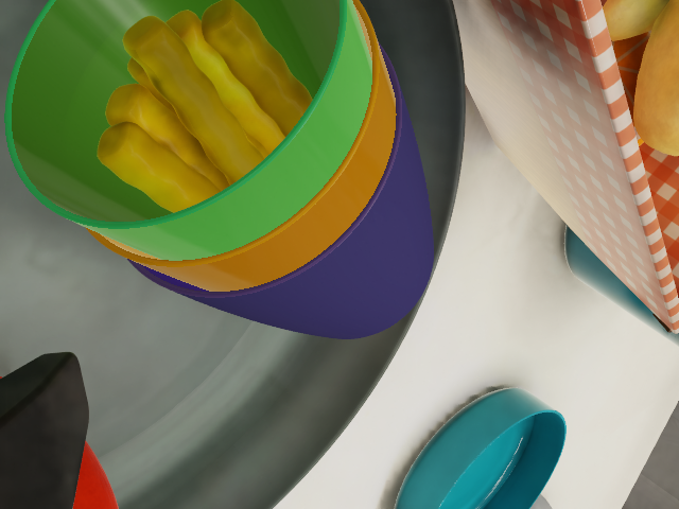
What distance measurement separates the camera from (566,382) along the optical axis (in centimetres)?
49.4

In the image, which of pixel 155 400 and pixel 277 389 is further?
pixel 277 389

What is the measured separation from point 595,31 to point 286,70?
0.259 ft

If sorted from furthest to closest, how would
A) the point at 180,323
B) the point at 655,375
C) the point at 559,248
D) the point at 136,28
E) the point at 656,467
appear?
the point at 656,467 → the point at 655,375 → the point at 559,248 → the point at 180,323 → the point at 136,28

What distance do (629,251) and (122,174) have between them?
6.11 inches

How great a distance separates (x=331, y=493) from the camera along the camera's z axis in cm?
38.3

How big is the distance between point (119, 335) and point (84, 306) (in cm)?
1.8

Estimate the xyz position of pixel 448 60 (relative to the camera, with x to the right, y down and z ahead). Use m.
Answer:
(0.032, -0.057, 0.238)

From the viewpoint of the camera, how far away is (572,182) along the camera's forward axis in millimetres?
257

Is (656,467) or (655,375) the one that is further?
(656,467)

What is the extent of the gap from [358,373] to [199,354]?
0.188 feet

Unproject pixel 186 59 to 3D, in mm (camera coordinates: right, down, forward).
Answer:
(-35, -45, 187)

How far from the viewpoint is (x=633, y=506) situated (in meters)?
1.19

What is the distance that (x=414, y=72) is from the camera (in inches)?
9.70

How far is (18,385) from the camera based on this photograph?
0.09m

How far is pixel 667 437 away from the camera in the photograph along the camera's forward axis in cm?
115.9

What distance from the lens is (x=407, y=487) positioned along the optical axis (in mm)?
411
